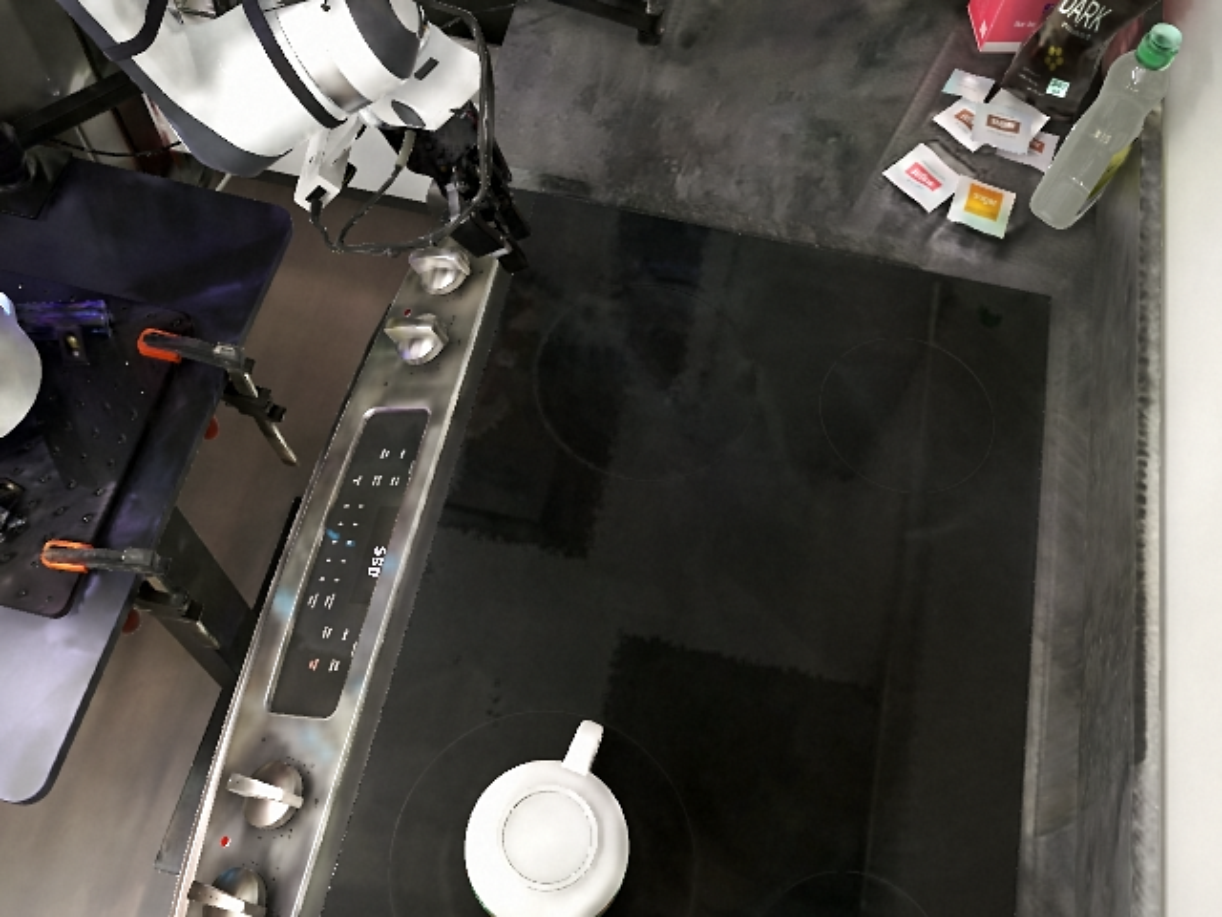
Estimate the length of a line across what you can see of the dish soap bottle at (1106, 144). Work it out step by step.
Real size ≈ 5.4 cm
Endpoints: (1075, 124), (1124, 156)
Size in the image = √((1124 − 1075)² + (156 − 124)²) = 59 px
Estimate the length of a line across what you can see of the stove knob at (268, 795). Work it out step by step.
Real size ≈ 5.2 cm
Endpoints: (240, 804), (301, 786)
Size in the image = √((301 − 240)² + (804 − 786)²) = 64 px
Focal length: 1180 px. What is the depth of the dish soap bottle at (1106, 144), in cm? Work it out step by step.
Distance from the camera = focal length × real size / size in the image = 1180 × 5.4 / 59 = 108.0 cm
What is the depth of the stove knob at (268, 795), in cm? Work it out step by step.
Distance from the camera = focal length × real size / size in the image = 1180 × 5.2 / 64 = 95.9 cm
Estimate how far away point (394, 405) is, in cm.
108.3
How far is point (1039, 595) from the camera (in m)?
1.014
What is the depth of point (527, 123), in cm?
120.9
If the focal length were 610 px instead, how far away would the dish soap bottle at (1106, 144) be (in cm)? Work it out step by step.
Distance from the camera = focal length × real size / size in the image = 610 × 5.4 / 59 = 55.8 cm
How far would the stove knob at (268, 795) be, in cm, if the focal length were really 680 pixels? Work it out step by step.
Distance from the camera = focal length × real size / size in the image = 680 × 5.2 / 64 = 55.2 cm
